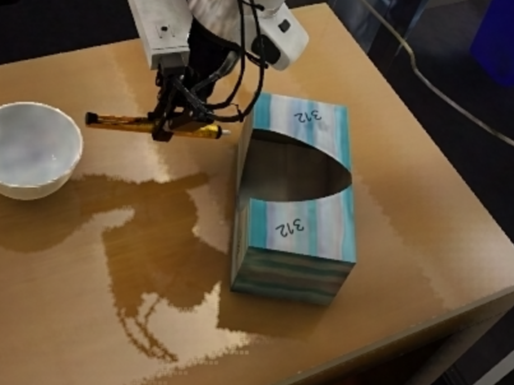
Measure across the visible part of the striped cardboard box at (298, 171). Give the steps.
Real size ≈ 24.4 cm
Edges: (291, 300), (302, 99)
Apparent size = √((302 − 291)² + (300 − 99)²) = 201 px
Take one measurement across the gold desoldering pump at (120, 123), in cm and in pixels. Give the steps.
Real size ≈ 8.7 cm
Edges: (85, 123), (157, 123)
Apparent size = 157 − 85 = 72 px
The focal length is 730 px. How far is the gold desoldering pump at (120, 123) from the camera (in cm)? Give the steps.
Depth = focal length × real size ÷ apparent size = 730 × 8.7 ÷ 72 = 88.2 cm
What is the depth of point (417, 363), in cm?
102.8
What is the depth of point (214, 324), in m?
0.81
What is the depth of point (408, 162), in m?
1.00
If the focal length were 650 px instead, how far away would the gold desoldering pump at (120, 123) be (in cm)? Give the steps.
Depth = focal length × real size ÷ apparent size = 650 × 8.7 ÷ 72 = 78.5 cm
